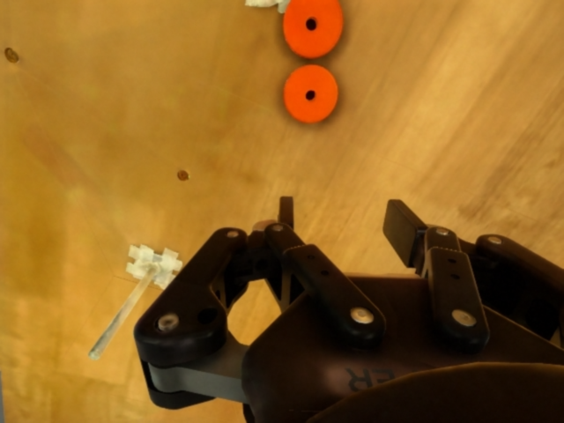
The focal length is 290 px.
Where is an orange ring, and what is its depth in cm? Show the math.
Position in the image: (293, 103)
Endpoints: (283, 94), (338, 94)
Apparent span = 338 − 283 = 55 px
Actual span ≈ 3.7 cm
Depth = focal length × actual span ÷ apparent span = 290 × 3.7 ÷ 55 = 19.5 cm
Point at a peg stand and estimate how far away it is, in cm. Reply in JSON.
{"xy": [159, 266], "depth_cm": 27.2}
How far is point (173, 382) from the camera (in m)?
0.074
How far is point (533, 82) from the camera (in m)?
0.199
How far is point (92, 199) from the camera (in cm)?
24.5
